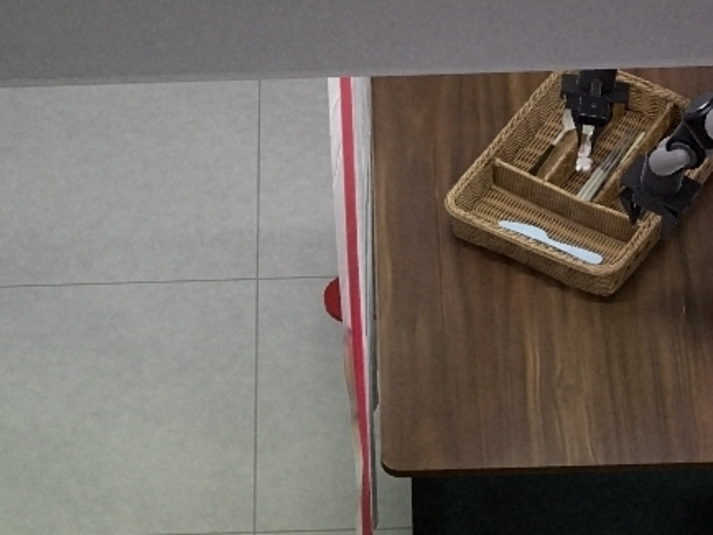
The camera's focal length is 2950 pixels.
How far back from the lens is the spot at pixel 552,529 (m)? No need to be exact. Use a full sentence.
The picture puts the spot at pixel 552,529 at a depth of 5.0 m.

How far back from the lens is the spot at pixel 132,443 (m)? No need to be exact. Use a full sentence.
The picture puts the spot at pixel 132,443 at a depth of 5.2 m.

How far back from the lens is the spot at pixel 4,412 (m)? No need to be exact. Use a full sentence.
The picture puts the spot at pixel 4,412 at a depth of 5.2 m.

How far back from the lens is the spot at pixel 600,137 (m)? No need to be exact. Use a full sentence.
The picture puts the spot at pixel 600,137 at a depth of 4.6 m.

How far back from the lens is the spot at pixel 331,422 (m)? No need to be exact. Use a full sentence.
The picture puts the spot at pixel 331,422 at a depth of 5.2 m.

How far back from the lens is the spot at pixel 427,395 (m)? No need to be exact. Use a full sentence.
The picture puts the spot at pixel 427,395 at a depth of 4.2 m.

